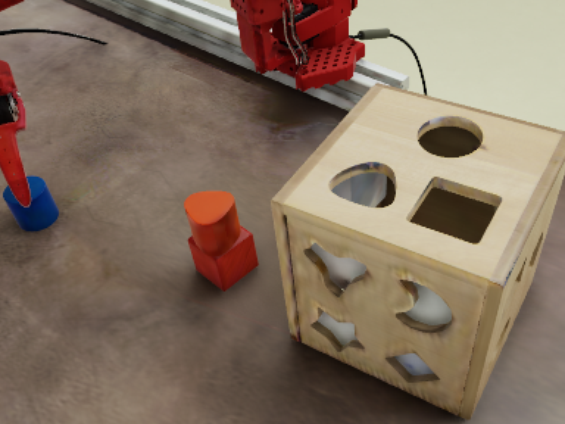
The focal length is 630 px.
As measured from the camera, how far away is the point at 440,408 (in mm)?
409

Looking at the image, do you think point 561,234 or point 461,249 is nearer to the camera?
point 461,249

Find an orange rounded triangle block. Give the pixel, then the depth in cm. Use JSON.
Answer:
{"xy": [214, 240], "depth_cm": 46.3}

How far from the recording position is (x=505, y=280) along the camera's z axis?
12.09 inches

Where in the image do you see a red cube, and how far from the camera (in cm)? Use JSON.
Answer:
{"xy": [224, 267], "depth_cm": 48.3}

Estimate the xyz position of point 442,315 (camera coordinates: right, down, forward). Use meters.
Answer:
(0.093, 0.061, 0.361)

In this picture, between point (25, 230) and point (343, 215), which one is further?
point (25, 230)

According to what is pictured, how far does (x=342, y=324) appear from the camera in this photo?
0.425 meters

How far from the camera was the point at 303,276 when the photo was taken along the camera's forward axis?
0.398 metres

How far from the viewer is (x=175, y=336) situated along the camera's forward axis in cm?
47.3

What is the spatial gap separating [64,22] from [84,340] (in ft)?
1.759

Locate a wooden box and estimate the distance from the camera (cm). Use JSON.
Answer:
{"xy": [459, 165], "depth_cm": 37.1}

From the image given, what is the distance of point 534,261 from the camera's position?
428 mm

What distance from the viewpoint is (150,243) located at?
54.7cm

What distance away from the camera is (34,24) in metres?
0.865

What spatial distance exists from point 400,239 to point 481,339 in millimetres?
73

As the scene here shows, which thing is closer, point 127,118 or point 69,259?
point 69,259

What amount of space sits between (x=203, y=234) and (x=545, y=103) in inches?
65.53

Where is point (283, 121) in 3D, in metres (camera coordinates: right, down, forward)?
(0.001, -0.094, 0.657)

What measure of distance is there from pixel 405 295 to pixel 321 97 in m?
0.365
